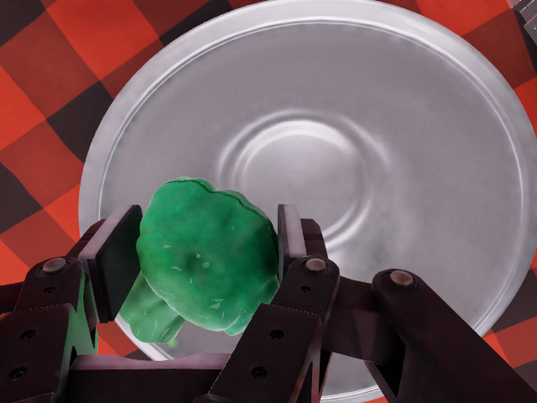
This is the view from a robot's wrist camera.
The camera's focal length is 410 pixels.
Query: If the gripper were to line up with pixel 373,34, would it shift left or right?
Result: Right.
Query: If the gripper were to line up with pixel 487,227, would it shift left or right?
Result: Right.
Query: If the gripper were to line up with pixel 505,356, would it shift left or right?
Result: Right.
Query: Does the TCP fall short of pixel 373,34 after 5 centimetres along its heading?
Result: No.
Query: how far till the fingertips are even with pixel 505,356
Report lengths in centimeters.
Result: 9.9 centimetres.
Query: Advance the TCP 9.6 centimetres along its approach direction: would it remain short of pixel 487,227?
Result: No.
Query: Self-check: in my camera frame, up or down to aim at pixel 373,34?
Result: Up.
